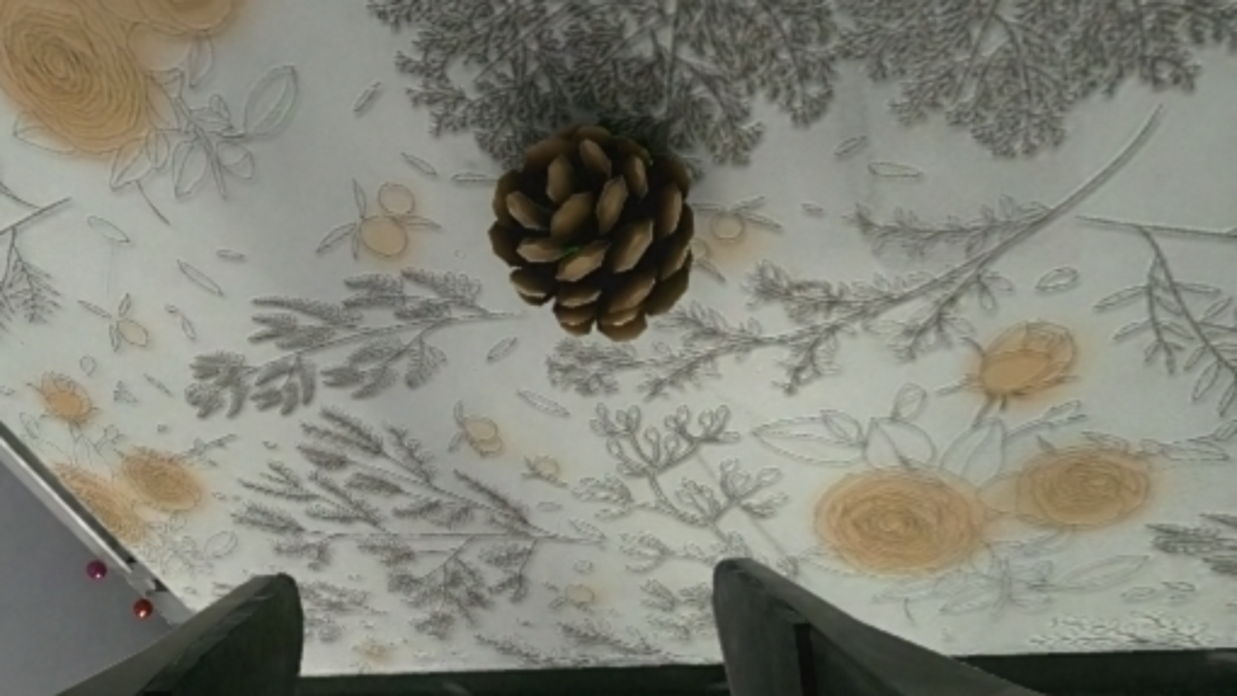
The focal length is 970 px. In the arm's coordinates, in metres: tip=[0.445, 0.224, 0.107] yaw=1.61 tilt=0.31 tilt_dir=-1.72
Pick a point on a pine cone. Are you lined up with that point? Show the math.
Pine cone: at (617, 200)
Where the gripper would land: (582, 321)
Gap right in the picture ≈ 0.005 m
Gap up in the picture ≈ 0.026 m
Picture right, in the arm's axes = (cos(yaw), sin(yaw)) = (cos(1.61), sin(1.61)) = (-0.039, 0.999)
Picture up, in the arm's axes = (-sin(yaw), cos(yaw)) = (-0.999, -0.039)
Move = gap right × picture right + gap up × picture up = 0.005 × (-0.039, 0.999) + 0.026 × (-0.999, -0.039) = (-0.026, 0.004) m
Goal = tip + move = (0.445, 0.224) + (-0.026, 0.004) = (0.419, 0.228) m
Length of the move = √((-0.026)² + 0.004²) = 0.026 m
Lined up (within 0.02 m)? 0.026 ≥ 0.02, so no
